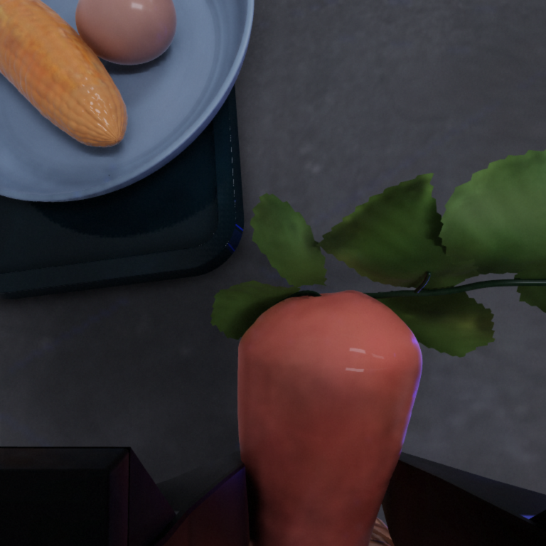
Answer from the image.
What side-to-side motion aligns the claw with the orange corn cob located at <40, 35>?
Measured sideways from the fingers, the position of the orange corn cob located at <40, 35> is 12.4 cm to the left.
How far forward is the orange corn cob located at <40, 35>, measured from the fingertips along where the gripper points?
Projected onto the approach axis, the distance from the fingertips to the orange corn cob located at <40, 35> comes to 9.5 cm.
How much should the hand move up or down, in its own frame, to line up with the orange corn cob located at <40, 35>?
The up/down offset of the orange corn cob located at <40, 35> from the tool axis, in gripper coordinates, is 17.1 cm up.
